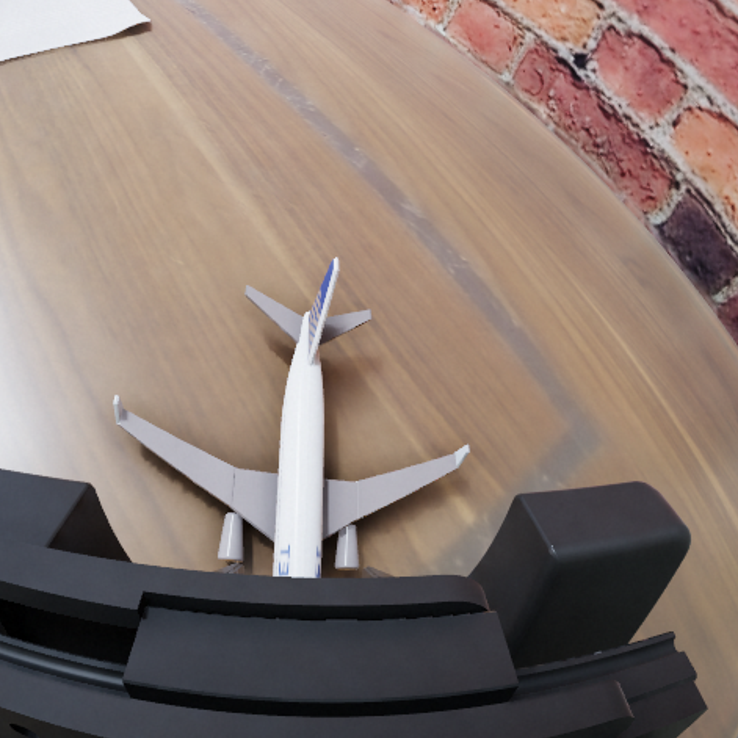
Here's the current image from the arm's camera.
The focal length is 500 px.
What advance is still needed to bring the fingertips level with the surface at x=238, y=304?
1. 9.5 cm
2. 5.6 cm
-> 1.
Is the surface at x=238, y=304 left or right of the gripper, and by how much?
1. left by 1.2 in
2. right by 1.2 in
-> 1.
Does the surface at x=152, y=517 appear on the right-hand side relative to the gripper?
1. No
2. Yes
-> 1.
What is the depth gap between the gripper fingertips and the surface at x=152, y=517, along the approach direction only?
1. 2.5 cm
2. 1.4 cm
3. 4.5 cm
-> 2.
